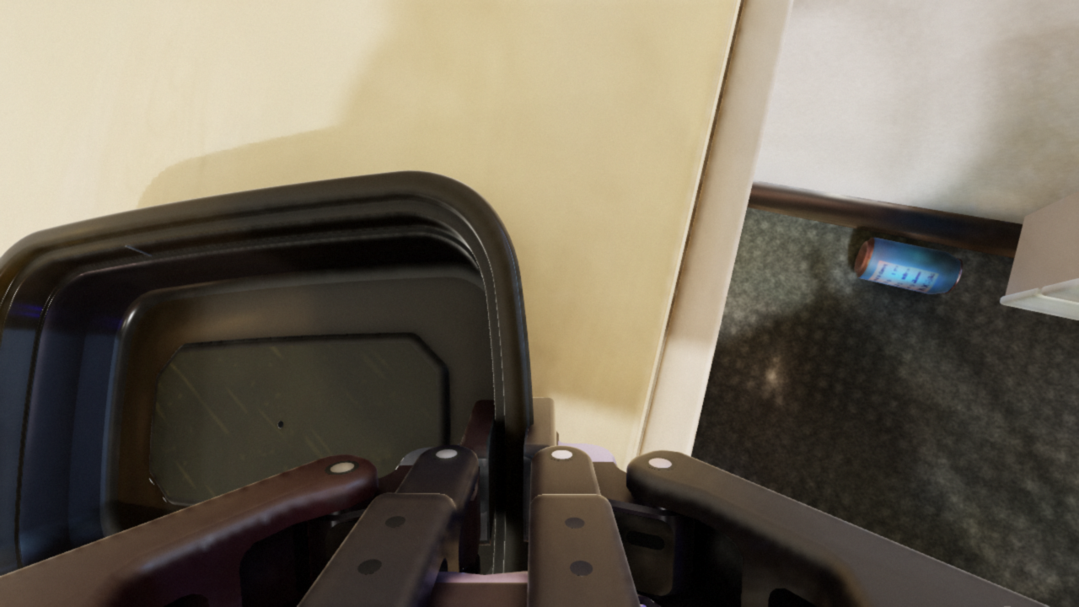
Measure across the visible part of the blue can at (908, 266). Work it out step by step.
Physical size ≈ 6.5 cm
Endpoints: (904, 288), (913, 245)
Size in the image = √((913 − 904)² + (288 − 245)²) = 44 px
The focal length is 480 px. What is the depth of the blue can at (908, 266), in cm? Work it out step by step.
Distance from the camera = focal length × physical size ÷ size in the image = 480 × 6.5 ÷ 44 = 70.9 cm
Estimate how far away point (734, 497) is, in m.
0.07
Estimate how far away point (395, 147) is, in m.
0.21
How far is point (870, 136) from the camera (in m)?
0.55
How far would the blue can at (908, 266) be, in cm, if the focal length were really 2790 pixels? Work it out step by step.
Distance from the camera = focal length × physical size ÷ size in the image = 2790 × 6.5 ÷ 44 = 412.2 cm
